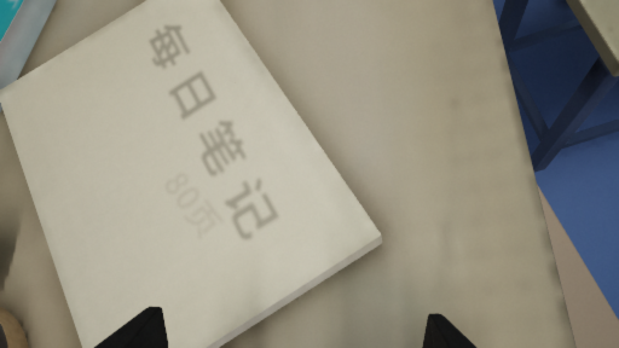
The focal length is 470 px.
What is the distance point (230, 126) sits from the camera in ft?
0.765

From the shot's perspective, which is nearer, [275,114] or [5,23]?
[275,114]

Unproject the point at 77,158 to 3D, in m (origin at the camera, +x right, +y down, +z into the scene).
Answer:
(-0.121, -0.008, 0.243)

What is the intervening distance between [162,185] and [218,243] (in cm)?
4.3

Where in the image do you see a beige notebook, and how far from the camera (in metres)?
[163, 162], 0.233 metres

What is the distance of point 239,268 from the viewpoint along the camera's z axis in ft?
0.678

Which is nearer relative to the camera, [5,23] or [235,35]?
[235,35]

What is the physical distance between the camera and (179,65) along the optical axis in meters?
0.252

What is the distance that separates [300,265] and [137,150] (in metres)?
0.105

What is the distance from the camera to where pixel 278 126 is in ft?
0.748

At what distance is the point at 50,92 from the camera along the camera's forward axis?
0.262 metres

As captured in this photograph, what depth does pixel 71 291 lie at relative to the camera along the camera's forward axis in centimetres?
21.8

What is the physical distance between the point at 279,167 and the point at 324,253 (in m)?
0.047

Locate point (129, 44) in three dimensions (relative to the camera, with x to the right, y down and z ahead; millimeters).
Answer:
(-102, -74, 264)

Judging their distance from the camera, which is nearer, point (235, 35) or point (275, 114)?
point (275, 114)

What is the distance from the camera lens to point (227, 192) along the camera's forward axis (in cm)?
22.1

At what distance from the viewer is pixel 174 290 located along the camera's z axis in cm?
20.9

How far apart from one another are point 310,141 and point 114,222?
103 millimetres
